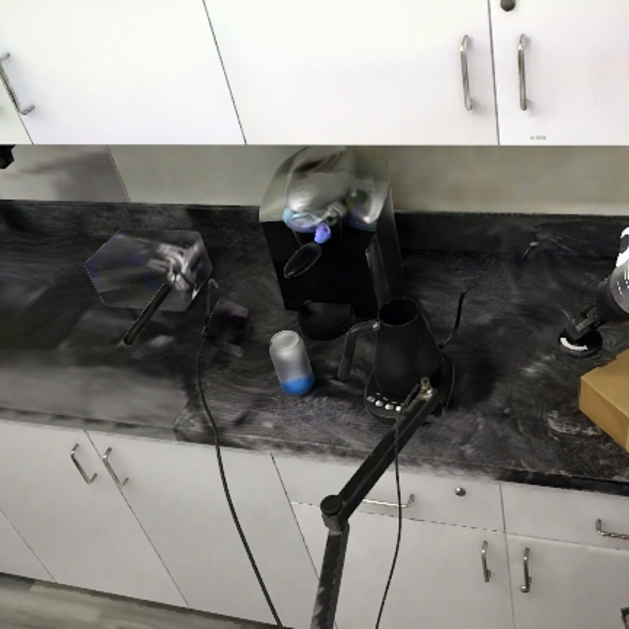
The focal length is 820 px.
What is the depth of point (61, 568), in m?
2.201
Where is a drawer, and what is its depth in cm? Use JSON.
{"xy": [472, 507], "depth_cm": 151.0}
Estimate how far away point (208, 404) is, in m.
1.618
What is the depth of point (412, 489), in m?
1.524
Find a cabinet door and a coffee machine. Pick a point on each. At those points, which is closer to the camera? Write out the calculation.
Cabinet door: pixel (95, 546), depth ≈ 205.4 cm
Coffee machine: pixel (341, 256), depth ≈ 165.4 cm
Depths: 165.4 < 205.4
Closer to the camera: coffee machine
